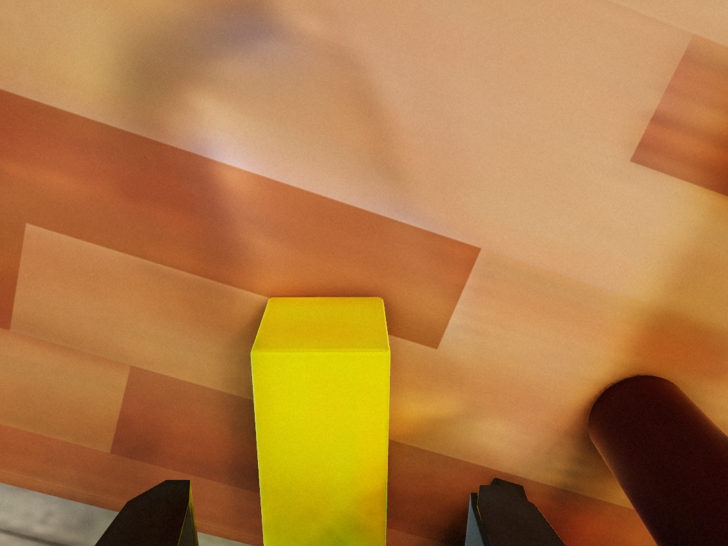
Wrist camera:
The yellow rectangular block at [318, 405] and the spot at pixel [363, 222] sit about 1.8 inches from each other.
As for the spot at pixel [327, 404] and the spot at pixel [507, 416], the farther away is the spot at pixel [507, 416].
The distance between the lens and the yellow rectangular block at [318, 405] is 4.8 inches.
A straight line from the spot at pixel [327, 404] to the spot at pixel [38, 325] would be 3.2 inches long.
